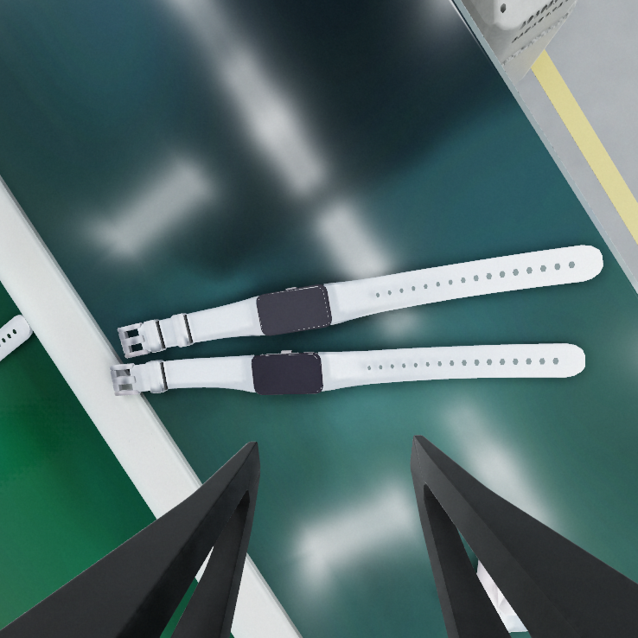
quick q: point [391, 408] under 10 centimetres from the cam?
[a] No
[b] Yes

a

Judging by depth only, is the watch at [413, 283] nearer to the viewer than point [575, 93]?
[a] No
[b] Yes

b

What distance is there between point [575, 93] and the watch at [413, 283]?
[a] 106.9 centimetres
[b] 421.9 centimetres
[c] 212.4 centimetres

a

More than 10 centimetres between the camera and point [341, 164]?
[a] Yes
[b] No

a

Has point [130, 318] got more than 40 centimetres of space between it and the camera?
[a] No
[b] Yes

a

